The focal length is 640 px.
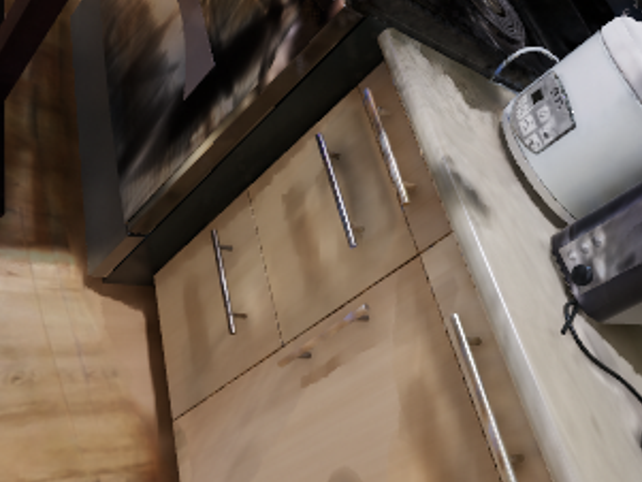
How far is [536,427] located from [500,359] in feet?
0.32

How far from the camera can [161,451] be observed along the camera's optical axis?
4.372 ft

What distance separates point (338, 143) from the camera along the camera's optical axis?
1.02 metres

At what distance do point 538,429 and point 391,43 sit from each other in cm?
55.0

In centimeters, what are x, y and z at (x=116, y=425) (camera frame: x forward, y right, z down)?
(130.1, -38.1, 34.3)

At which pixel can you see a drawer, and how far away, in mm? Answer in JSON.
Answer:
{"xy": [199, 314], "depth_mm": 1254}

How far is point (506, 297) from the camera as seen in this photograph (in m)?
0.73

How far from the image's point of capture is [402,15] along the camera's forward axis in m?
0.90

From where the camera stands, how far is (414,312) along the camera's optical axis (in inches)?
33.85

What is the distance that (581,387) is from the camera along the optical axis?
740 mm

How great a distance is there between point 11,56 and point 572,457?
120.2 centimetres

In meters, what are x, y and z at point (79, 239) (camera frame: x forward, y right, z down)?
(1.444, -0.512, -0.009)

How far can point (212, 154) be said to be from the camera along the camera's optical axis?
3.584 feet

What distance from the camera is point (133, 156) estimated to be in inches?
49.56
